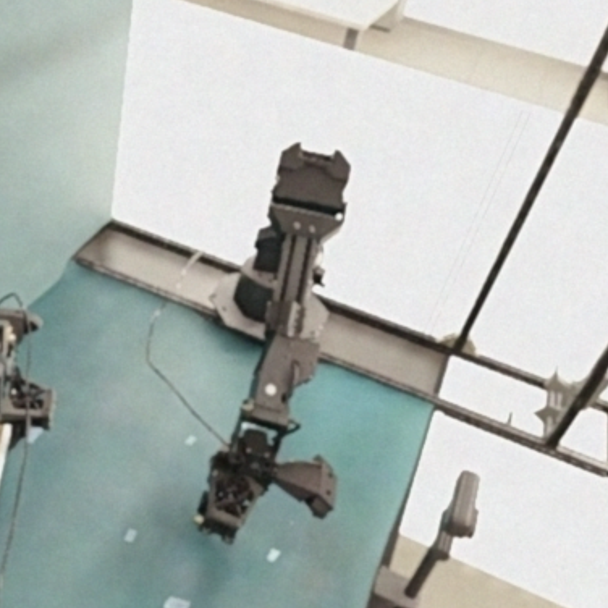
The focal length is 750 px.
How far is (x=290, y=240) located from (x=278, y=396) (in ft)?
0.692

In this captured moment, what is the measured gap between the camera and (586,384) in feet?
3.964

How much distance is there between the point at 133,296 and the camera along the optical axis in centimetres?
135.9

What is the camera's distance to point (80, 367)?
117.5cm

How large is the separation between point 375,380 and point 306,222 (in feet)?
1.425

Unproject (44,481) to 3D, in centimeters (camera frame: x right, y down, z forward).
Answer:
(-35.1, 24.1, 97.4)

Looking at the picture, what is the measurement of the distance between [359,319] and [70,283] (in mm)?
551

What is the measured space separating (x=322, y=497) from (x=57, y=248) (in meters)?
0.716

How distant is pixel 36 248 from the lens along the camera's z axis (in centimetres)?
125.5

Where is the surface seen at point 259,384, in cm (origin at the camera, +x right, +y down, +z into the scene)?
(-5.2, 9.2, 86.2)

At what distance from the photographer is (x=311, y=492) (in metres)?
0.893

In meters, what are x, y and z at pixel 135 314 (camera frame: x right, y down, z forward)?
(-0.302, 0.019, 1.324)

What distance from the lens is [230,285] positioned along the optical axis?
4.566ft

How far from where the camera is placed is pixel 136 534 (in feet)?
3.103

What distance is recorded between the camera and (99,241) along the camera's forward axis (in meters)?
1.491

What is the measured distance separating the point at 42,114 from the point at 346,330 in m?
0.666

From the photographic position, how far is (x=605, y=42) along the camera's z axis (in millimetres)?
1152
